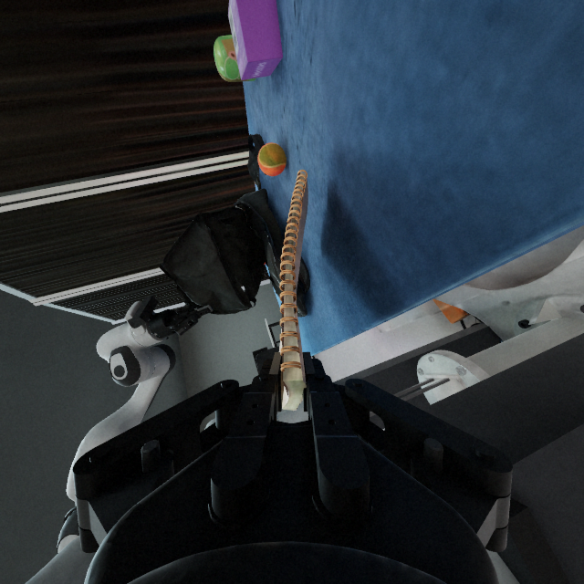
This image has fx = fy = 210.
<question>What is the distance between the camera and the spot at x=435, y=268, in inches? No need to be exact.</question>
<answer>The spot at x=435, y=268 sits about 5 in away.</answer>
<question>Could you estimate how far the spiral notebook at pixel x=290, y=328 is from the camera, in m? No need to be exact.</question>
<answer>Maybe 0.12 m.</answer>
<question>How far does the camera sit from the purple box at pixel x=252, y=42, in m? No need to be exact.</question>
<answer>That's 0.24 m.</answer>
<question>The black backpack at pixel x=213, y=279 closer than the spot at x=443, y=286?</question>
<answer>No</answer>
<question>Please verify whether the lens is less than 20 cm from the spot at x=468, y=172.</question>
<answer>Yes</answer>
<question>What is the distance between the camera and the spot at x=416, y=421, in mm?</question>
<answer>Around 77 mm.</answer>
